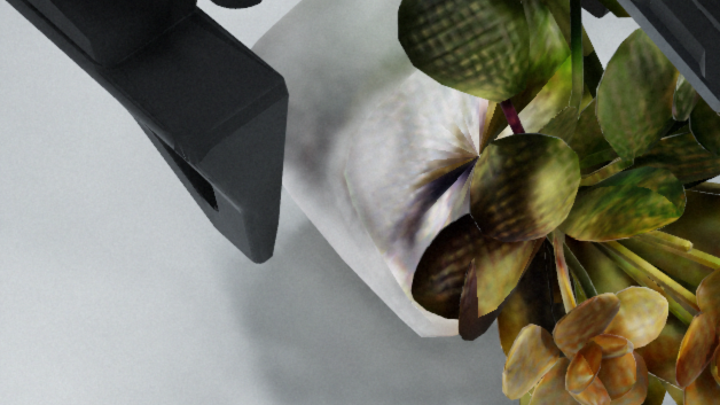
So how much further back is the point at <392, 201> than the point at <81, 34>, then? Report lengths in centimeters.
Answer: 6.6 centimeters
Can you tell how far the point at <47, 2> is from the camera? Report lengths in centimeters.
Answer: 38.6 centimeters
Work out how far the point at <392, 201> is from the point at <688, 309>. Report lengths in centimeters.
Answer: 5.8 centimeters
What's the straight distance from the point at <456, 122> over to the point at <706, 150>? Report lengths in centimeters.
Answer: 6.0 centimeters
How far does the point at <383, 10> sit from the point at <81, 34>? Report lengths in centimeters.
Answer: 8.4 centimeters
